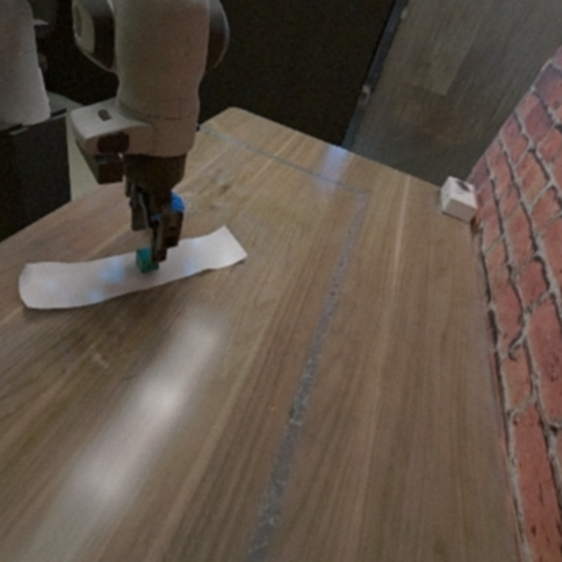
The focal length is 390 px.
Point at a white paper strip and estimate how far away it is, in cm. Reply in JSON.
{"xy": [50, 288], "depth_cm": 51.0}
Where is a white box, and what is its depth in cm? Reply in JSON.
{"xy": [466, 207], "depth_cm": 95.6}
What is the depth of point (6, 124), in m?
0.784
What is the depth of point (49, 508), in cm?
34.3
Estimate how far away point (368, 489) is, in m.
0.423
